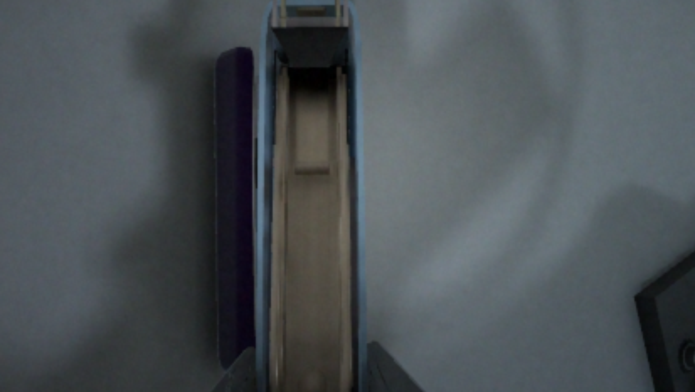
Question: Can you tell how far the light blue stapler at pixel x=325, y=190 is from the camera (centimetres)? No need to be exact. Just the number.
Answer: 14

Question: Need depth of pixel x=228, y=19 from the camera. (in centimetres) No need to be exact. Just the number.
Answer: 24

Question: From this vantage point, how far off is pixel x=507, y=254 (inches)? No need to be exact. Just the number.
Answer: 12

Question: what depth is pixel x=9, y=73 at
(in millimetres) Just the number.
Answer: 198

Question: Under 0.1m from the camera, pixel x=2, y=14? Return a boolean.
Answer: False

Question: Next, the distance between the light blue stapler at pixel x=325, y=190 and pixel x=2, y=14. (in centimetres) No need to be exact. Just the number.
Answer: 11

